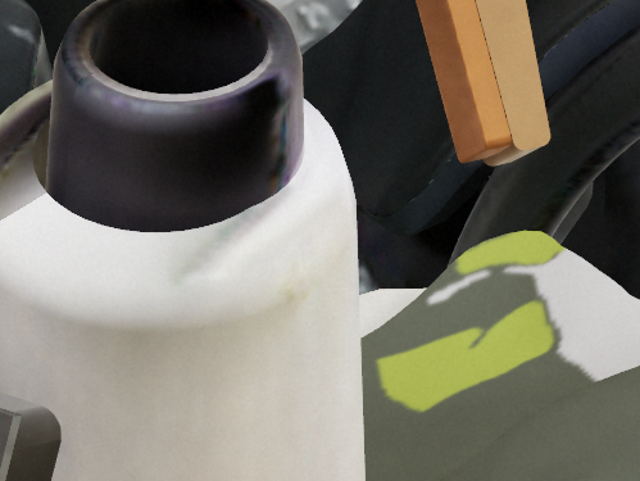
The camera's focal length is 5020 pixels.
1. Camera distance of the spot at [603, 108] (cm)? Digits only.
103.4
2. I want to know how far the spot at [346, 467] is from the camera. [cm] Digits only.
56.2
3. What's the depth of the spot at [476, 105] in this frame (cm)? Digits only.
55.1
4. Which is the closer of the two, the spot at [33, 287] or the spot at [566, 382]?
spot at [33, 287]
